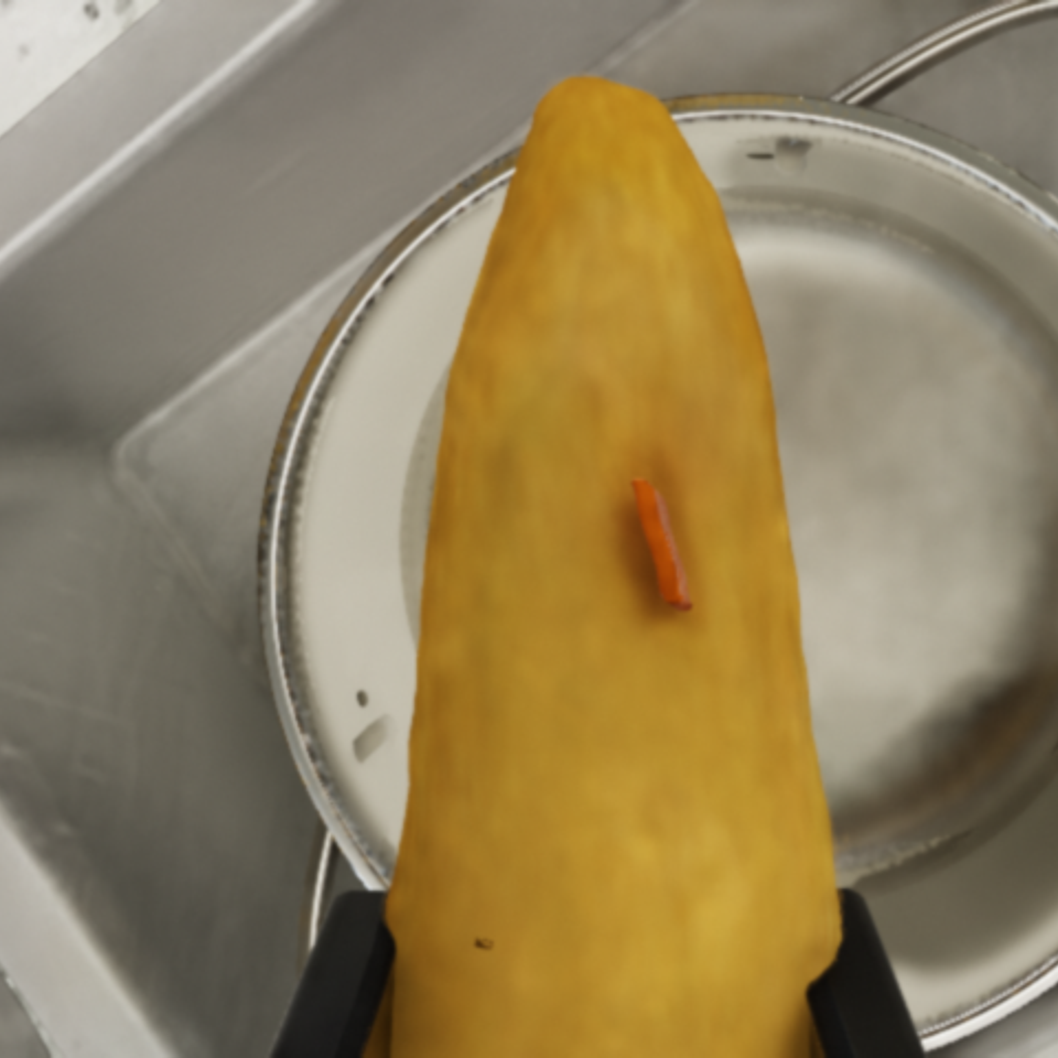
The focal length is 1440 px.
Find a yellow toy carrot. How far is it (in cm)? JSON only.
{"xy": [622, 618], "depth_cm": 10.2}
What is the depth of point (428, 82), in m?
0.214
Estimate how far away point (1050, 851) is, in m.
0.209
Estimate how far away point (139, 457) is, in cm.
26.4
